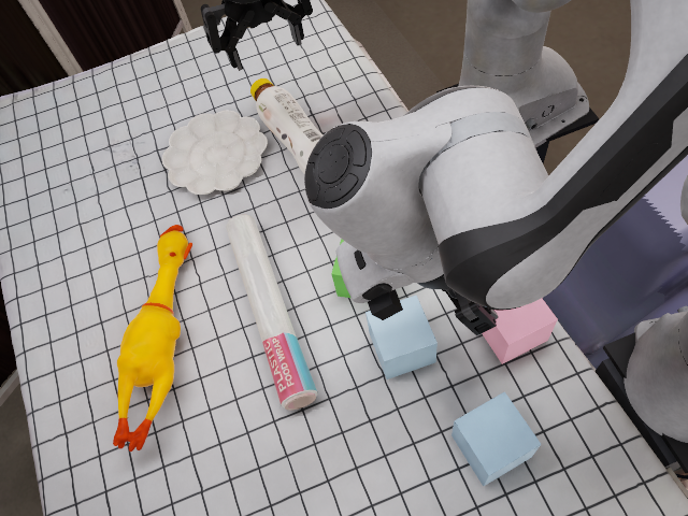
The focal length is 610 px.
length (the plastic food wrap roll) = 30 cm.
which nearer the plastic food wrap roll or the white drink bottle @ <282, 109> = The plastic food wrap roll.
the plastic food wrap roll width across = 4 cm.
width (the white paint palette) = 18 cm.
the white paint palette/the rubber chicken closer to camera = The rubber chicken.
